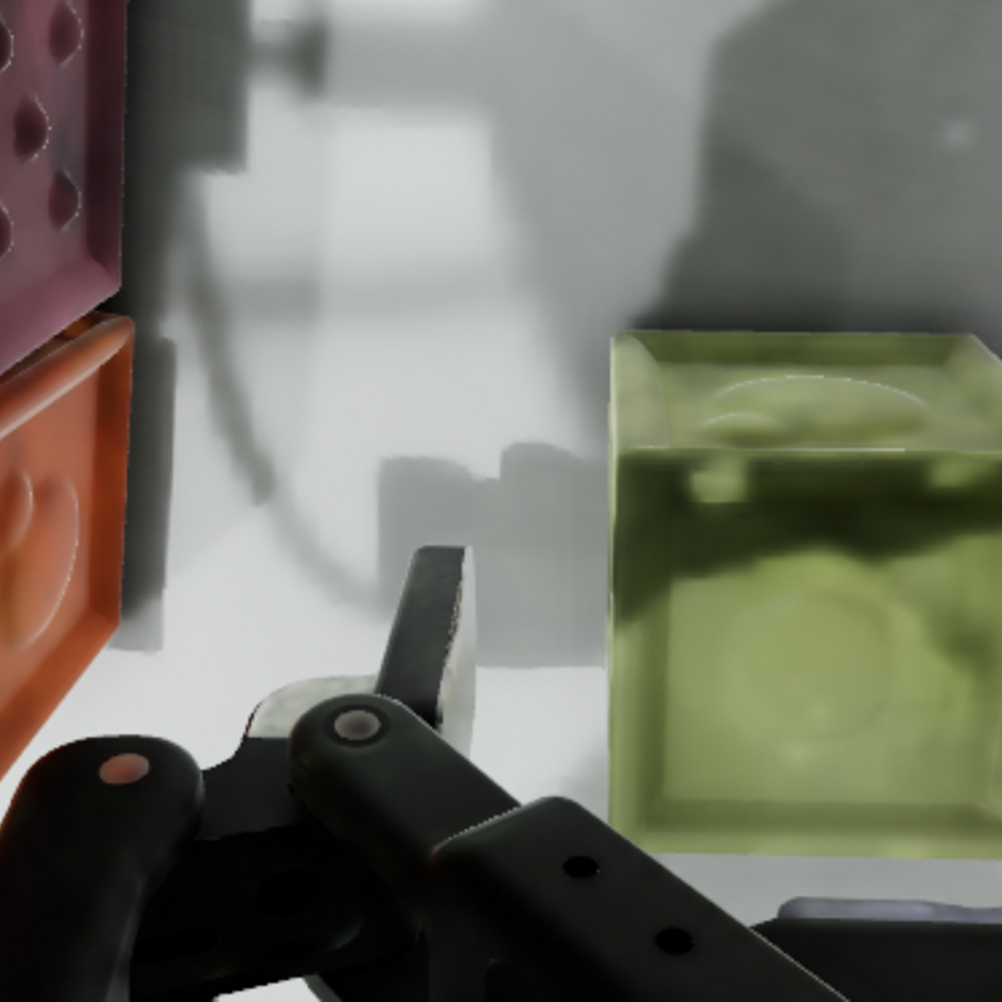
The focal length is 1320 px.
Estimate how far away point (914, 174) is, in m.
0.187
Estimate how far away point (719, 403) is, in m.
0.171
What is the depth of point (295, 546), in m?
0.211
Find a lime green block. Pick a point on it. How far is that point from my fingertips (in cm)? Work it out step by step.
Where the fingertips would meet: pixel (809, 574), depth ≈ 17.2 cm
Lime green block: pixel (903, 487), depth ≈ 14.7 cm
Forward = object depth − fingertip depth = 14.7 − 17.2 = -2.5 cm
Right of the fingertips ≈ 0.6 cm
Down from the fingertips ≈ -1.2 cm
Distance = √(forward² + right² + down²) = √((-2.5)² + 0.6² + (-1.2)²) = 2.8 cm
